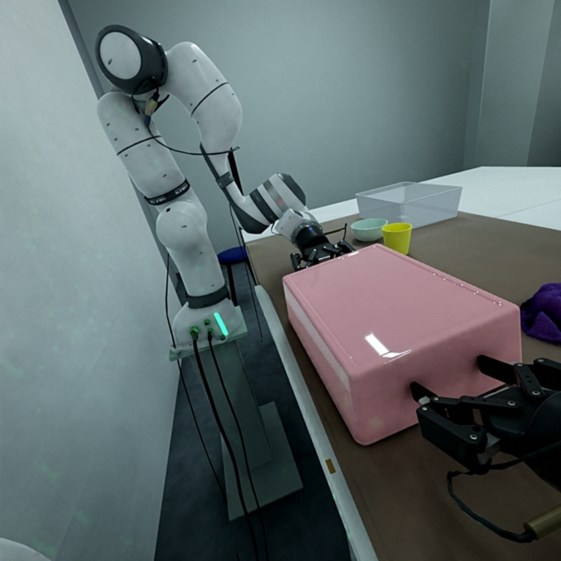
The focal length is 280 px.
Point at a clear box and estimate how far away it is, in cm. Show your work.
Location: (437, 201)
Endpoints: (356, 201), (457, 209)
Size in the image = √((457 - 356)² + (209 - 201)²) = 101 px
Actual size ≈ 36.7 cm
Depth = focal length · actual size / size in the image = 280 · 36.7 / 101 = 101.7 cm
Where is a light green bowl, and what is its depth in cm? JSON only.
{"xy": [369, 232], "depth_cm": 89.1}
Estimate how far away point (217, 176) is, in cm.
66.4
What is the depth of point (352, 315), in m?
0.39
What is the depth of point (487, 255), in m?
0.69
